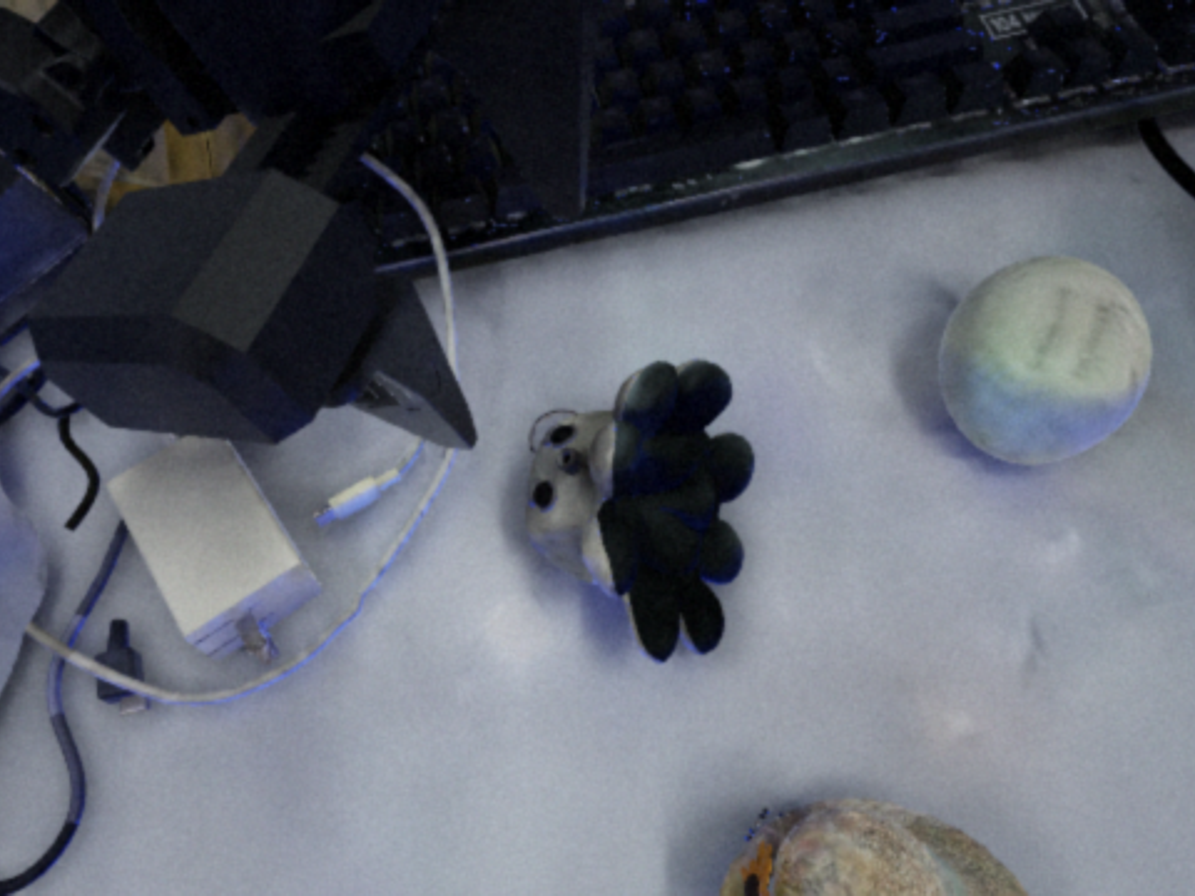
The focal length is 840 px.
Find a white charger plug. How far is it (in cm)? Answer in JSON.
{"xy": [237, 598], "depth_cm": 26.9}
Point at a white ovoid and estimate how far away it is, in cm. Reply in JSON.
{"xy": [1014, 357], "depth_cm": 27.4}
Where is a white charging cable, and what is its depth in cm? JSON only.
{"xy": [56, 648], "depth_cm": 27.2}
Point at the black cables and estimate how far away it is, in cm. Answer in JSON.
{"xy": [11, 884], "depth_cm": 25.8}
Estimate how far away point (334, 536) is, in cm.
31.0
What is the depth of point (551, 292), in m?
0.356
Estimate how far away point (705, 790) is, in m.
0.260
